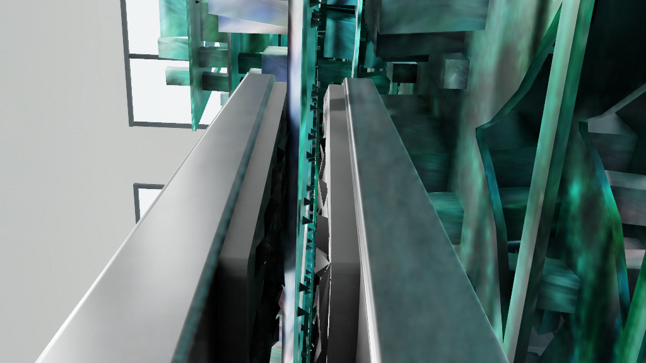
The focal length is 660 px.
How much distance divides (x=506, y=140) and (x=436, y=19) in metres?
0.04

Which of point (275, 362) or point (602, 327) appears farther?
point (275, 362)

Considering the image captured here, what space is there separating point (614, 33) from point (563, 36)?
3.3 cm

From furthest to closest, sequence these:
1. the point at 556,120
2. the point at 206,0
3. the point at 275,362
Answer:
the point at 206,0
the point at 275,362
the point at 556,120

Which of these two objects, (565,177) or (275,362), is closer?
(565,177)

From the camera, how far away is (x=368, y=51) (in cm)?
30.9

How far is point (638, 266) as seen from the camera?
11.1 cm

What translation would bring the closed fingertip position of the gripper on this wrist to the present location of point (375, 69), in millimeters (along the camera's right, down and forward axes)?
(36, -67, 321)

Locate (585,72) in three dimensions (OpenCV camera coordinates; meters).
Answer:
(0.045, -0.019, 0.112)

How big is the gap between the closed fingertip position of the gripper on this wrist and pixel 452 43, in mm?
45

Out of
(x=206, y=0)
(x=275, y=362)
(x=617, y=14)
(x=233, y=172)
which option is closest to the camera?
(x=233, y=172)

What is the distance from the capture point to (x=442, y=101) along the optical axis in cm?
14.2

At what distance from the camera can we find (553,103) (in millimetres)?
78

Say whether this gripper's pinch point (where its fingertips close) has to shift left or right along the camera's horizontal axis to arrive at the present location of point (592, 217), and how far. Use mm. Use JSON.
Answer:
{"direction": "right", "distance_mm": 47}

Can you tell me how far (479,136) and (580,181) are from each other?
0.02 m

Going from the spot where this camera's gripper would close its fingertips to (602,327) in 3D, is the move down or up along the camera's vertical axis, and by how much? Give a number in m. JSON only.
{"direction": "down", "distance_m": 0.026}

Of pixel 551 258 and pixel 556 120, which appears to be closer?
pixel 556 120

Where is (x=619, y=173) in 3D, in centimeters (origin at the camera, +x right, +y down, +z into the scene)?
(5.7, -0.2, 12.6)

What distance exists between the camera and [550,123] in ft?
0.26

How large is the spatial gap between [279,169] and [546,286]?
6.7 centimetres

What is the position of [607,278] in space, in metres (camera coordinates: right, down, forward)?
(0.044, 0.015, 0.102)

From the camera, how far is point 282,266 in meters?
0.08

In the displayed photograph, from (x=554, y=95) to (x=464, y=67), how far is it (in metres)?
0.04

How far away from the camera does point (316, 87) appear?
182 mm

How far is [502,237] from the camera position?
0.324 feet

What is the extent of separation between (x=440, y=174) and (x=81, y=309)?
104 millimetres

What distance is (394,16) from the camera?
10.8 centimetres
